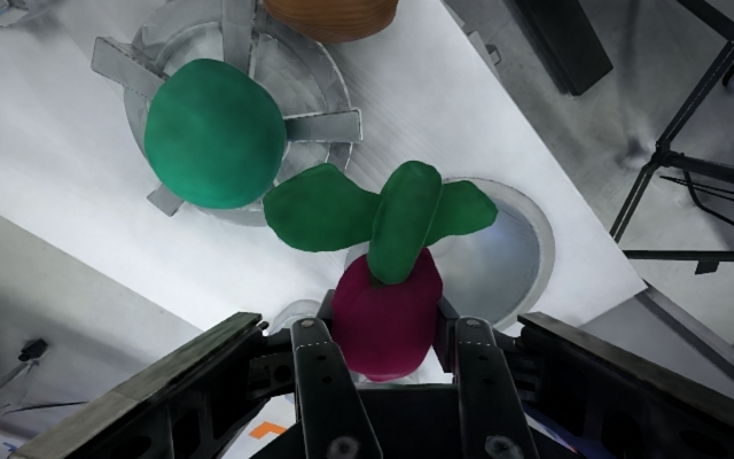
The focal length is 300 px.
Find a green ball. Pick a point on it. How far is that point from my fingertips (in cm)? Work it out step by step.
Where the fingertips would meet: pixel (382, 308), depth ≈ 15.1 cm
Green ball: pixel (207, 142), depth ≈ 12.2 cm
Forward = object depth - fingertip depth = 12.2 - 15.1 = -2.9 cm
Right of the fingertips ≈ -7.3 cm
Down from the fingertips ≈ -7.5 cm
Distance = √(forward² + right² + down²) = √((-2.9)² + (-7.3)² + (-7.5)²) = 10.9 cm
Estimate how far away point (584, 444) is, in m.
0.080
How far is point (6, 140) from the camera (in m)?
0.190
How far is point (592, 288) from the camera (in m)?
0.248
